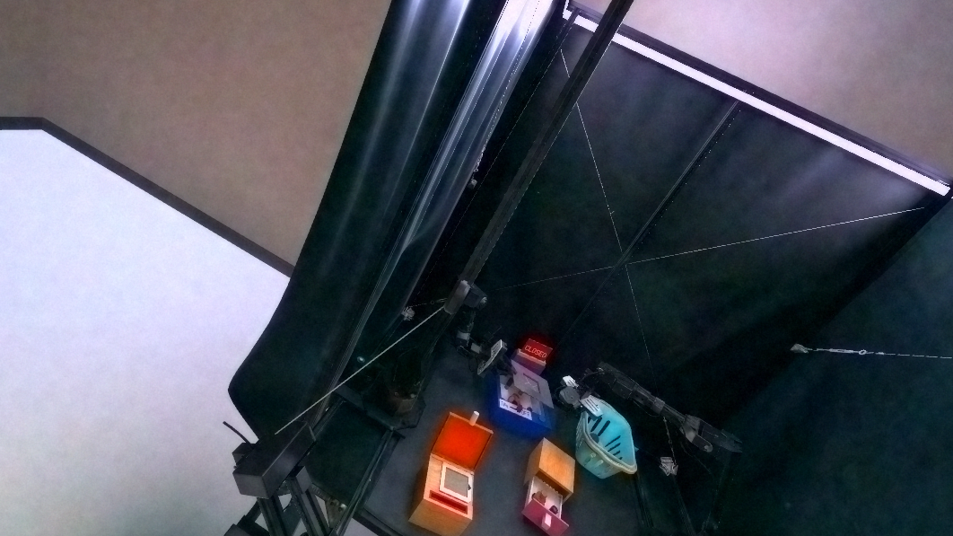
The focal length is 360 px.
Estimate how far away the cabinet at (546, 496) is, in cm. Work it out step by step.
Physical size ≈ 24.4 cm
Edges: (542, 529), (554, 444)
Size in the image = √((554 − 542)² + (529 − 444)²) = 86 px
Depth = focal length × physical size ÷ size in the image = 360 × 24.4 ÷ 86 = 102.1 cm
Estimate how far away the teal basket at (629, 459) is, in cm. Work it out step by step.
Physical size ≈ 20.8 cm
Edges: (576, 440), (631, 431)
Size in the image = √((631 − 576)² + (440 − 431)²) = 56 px
Depth = focal length × physical size ÷ size in the image = 360 × 20.8 ÷ 56 = 133.7 cm
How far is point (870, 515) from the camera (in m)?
0.853
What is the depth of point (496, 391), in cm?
128.6
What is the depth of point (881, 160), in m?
1.012
